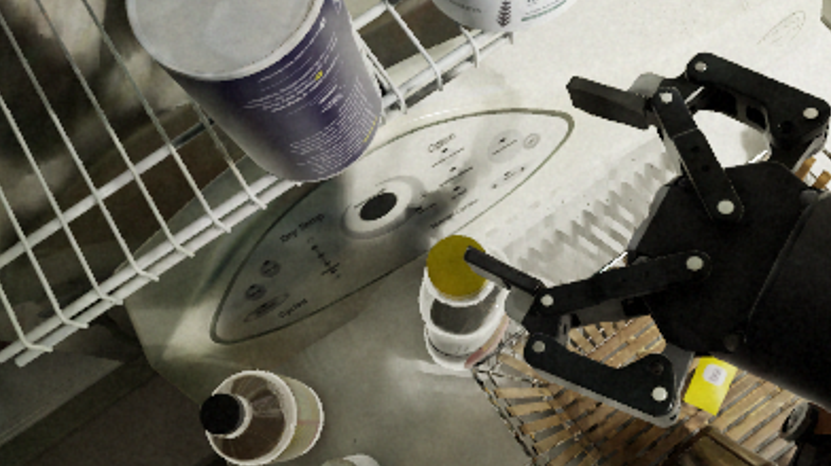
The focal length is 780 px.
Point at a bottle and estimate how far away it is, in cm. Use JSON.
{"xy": [276, 418], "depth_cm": 57.8}
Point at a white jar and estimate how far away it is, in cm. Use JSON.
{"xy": [535, 1], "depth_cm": 40.3}
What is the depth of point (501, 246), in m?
0.719
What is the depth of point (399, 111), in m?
0.457
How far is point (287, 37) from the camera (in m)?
0.306
